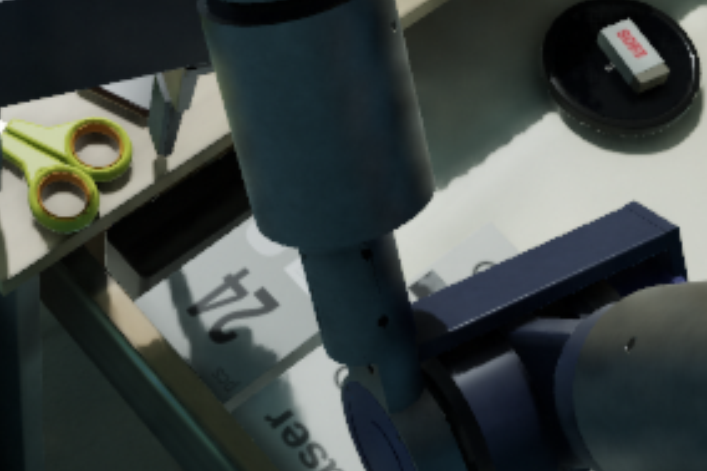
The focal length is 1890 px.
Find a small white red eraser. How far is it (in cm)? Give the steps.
Location: (623, 48)
Opposite edges: (610, 25), (654, 84)
Span in the image = √((654 - 610)² + (84 - 25)²) = 74 px
Actual span ≈ 4.2 cm
Depth = focal length × actual span / span in the image = 1890 × 4.2 / 74 = 107.3 cm
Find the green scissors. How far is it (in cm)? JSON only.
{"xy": [58, 155], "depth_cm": 91.4}
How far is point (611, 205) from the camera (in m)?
1.023
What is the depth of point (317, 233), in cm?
70.3
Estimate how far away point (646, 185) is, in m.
1.029
